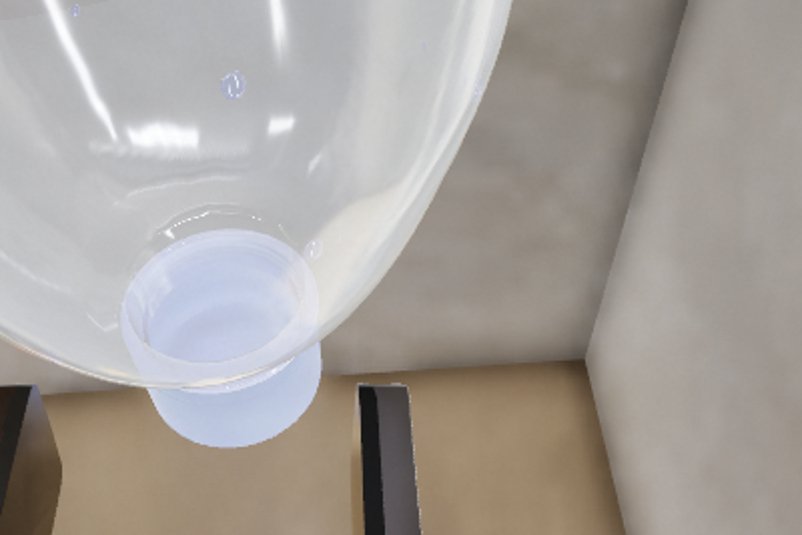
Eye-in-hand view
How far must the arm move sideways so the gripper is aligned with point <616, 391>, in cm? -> It's 8.4 cm right.
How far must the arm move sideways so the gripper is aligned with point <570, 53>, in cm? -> It's 5.9 cm right.
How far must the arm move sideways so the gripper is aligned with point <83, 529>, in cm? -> It's 3.5 cm left.
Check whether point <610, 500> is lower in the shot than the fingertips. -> Yes.
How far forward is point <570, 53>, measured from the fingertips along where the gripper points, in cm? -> I'd say 5.4 cm.
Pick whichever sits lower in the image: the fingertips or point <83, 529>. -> Point <83, 529> is lower in the image.
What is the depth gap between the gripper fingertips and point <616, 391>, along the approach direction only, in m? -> 0.047 m more.
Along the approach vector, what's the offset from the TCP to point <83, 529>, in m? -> Looks like 0.033 m.
